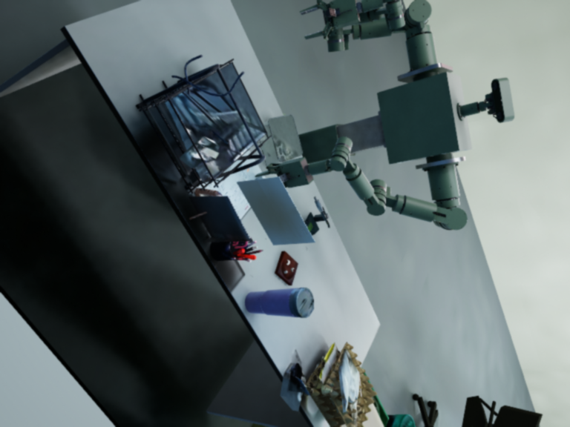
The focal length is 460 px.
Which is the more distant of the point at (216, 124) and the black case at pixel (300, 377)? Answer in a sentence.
It's the black case at pixel (300, 377).
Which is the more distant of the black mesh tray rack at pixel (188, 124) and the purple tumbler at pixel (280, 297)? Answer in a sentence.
It's the purple tumbler.
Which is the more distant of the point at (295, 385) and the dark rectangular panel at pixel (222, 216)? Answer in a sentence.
It's the point at (295, 385).
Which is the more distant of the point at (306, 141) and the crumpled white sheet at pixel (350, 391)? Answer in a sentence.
It's the point at (306, 141).
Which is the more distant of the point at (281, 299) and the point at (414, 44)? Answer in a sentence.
It's the point at (414, 44).
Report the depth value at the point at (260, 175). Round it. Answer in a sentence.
It's about 175 cm away.
